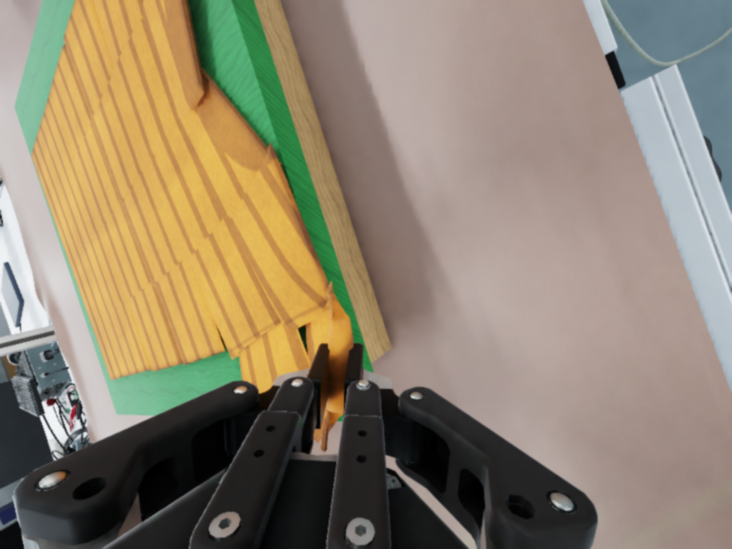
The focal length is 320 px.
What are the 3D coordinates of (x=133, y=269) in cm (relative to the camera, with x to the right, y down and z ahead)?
(-23.3, -0.5, 32.6)

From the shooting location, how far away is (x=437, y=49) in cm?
20.4

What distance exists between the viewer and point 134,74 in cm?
25.6

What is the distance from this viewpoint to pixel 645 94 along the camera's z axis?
158mm

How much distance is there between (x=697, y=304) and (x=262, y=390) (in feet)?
0.827

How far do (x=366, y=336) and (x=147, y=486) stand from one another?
163mm

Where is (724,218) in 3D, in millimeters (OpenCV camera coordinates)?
(167, -26, 151)

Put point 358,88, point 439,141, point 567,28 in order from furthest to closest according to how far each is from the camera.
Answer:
point 358,88, point 439,141, point 567,28

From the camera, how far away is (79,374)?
80.5 cm

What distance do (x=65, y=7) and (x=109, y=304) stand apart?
11.85 inches

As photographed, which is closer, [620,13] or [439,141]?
[439,141]

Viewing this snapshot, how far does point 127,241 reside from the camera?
1.058 feet

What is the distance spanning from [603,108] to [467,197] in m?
0.080

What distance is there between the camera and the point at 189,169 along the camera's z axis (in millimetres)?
239

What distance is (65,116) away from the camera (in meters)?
0.349

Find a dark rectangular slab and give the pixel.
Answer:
(12, 299)

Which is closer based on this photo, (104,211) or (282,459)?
(282,459)

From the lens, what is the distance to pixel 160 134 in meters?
0.252
